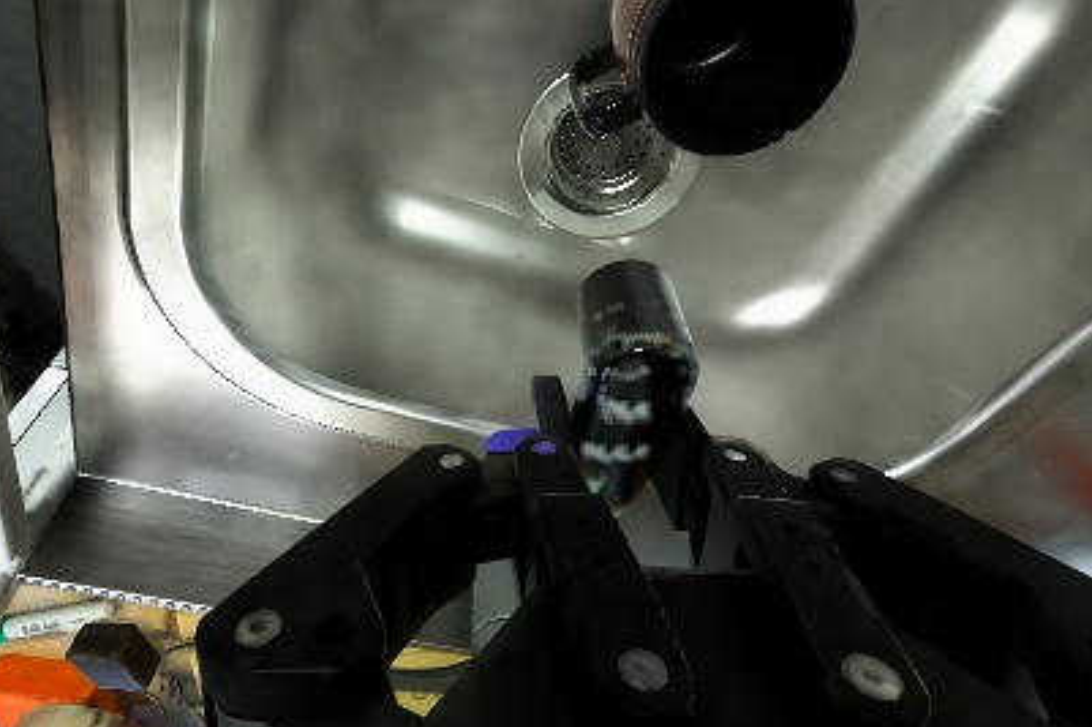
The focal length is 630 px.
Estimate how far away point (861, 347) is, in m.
0.42
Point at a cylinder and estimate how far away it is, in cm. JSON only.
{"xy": [652, 371], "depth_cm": 12.5}
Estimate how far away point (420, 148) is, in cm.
39.4
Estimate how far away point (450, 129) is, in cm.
38.7
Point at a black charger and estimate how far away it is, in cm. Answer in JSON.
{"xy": [99, 652], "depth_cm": 45.1}
